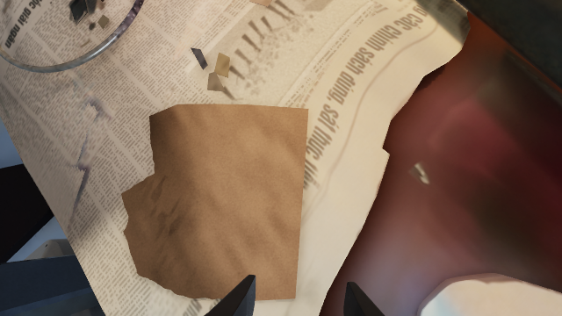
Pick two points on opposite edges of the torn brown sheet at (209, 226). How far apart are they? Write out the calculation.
Physical size ≈ 16.0 cm
Endpoints: (205, 297), (218, 103)
Size in pixels = √((218 − 205)² + (297 − 103)²) = 194 px
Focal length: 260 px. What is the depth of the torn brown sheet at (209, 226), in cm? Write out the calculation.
Depth = focal length × physical size ÷ size in pixels = 260 × 16.0 ÷ 194 = 21.4 cm
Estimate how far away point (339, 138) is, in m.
0.211
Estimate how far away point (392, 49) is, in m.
0.216
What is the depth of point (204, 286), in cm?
20.1
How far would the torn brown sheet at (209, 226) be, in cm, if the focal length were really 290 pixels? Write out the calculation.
Depth = focal length × physical size ÷ size in pixels = 290 × 16.0 ÷ 194 = 23.9 cm
